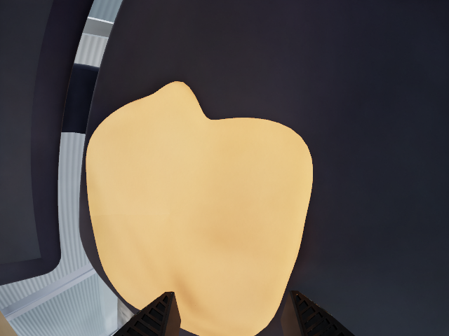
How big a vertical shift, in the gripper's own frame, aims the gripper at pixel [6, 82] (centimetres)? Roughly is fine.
13 up
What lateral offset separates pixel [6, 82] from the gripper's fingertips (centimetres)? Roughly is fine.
19 left
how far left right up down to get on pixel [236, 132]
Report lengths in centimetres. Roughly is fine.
0 right, 7 up
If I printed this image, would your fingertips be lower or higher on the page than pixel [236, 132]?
lower
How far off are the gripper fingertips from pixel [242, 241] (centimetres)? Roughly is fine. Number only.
5
